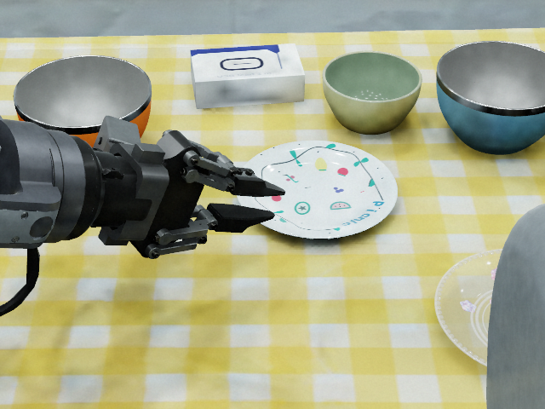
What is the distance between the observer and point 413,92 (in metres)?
0.985

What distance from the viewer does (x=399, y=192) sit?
0.950 metres

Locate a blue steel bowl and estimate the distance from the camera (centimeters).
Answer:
(530,87), 102.8 centimeters

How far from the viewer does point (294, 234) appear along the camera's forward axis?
0.882m

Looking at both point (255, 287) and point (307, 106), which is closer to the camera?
point (255, 287)

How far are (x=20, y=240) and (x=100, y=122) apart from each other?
0.383m

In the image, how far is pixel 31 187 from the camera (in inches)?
25.51

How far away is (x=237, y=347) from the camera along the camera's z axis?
0.798 meters

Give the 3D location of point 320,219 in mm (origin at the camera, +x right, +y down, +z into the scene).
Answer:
(41, 13, 912)

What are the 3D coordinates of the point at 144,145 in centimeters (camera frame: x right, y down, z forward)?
(-8.7, -4.0, 72.6)

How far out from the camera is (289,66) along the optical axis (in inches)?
41.69

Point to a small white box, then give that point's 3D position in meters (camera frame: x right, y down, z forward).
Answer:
(259,73), at (-0.013, -0.128, 1.047)

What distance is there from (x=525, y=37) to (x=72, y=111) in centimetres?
50.6

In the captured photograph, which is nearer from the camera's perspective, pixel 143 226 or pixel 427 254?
pixel 143 226

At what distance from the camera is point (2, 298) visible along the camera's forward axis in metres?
0.837

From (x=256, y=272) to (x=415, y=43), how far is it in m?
0.412

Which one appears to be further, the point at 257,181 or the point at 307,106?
the point at 307,106

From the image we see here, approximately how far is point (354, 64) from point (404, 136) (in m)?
0.091

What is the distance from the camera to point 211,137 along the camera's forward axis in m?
1.015

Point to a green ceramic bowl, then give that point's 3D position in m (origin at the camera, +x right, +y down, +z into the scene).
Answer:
(383, 89), at (0.110, -0.113, 1.053)
